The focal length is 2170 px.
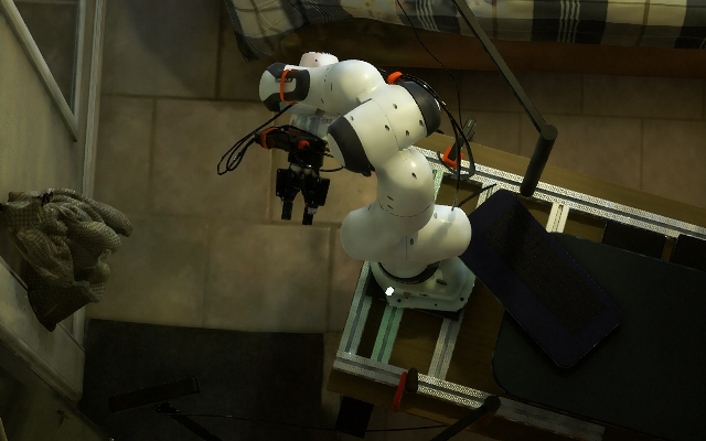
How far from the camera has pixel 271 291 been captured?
17.649 ft

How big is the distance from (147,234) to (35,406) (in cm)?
139.6

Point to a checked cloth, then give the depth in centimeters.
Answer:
(61, 280), 433.9 centimeters

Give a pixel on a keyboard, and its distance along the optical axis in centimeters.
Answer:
(548, 283), 442.6 centimeters

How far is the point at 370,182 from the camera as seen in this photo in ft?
17.823

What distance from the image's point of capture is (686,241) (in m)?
4.556

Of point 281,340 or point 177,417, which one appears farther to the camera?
point 281,340

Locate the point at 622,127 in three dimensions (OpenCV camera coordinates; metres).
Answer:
(0.679, -0.235, 5.460)

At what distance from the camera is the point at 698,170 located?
543.8cm

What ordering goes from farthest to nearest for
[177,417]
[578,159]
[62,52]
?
1. [578,159]
2. [62,52]
3. [177,417]

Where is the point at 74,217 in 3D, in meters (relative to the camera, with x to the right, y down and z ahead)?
(-0.547, -0.005, 4.264)

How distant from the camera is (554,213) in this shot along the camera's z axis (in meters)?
4.634

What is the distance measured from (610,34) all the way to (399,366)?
93.6 centimetres

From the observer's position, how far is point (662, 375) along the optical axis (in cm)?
440.9

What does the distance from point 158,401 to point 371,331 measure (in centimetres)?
66.5

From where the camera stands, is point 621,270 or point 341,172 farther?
point 341,172

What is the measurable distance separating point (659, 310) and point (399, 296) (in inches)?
21.53

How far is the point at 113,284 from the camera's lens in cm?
538.3

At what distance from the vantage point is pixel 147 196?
5425 mm
